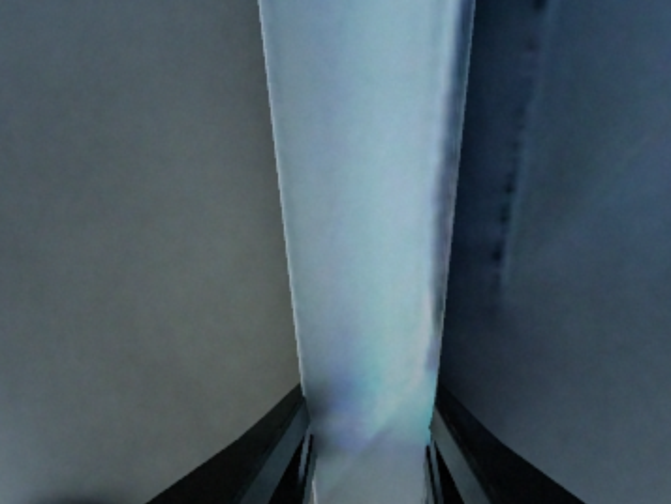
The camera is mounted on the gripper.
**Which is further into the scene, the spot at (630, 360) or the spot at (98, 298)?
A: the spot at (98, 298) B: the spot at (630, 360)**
A: the spot at (98, 298)

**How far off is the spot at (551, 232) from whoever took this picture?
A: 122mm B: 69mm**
B: 69mm

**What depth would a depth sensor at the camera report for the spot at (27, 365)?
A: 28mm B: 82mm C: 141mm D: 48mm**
C: 141mm

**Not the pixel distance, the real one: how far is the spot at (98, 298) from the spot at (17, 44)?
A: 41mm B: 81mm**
B: 81mm

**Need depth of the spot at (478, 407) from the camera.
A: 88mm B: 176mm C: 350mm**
A: 88mm

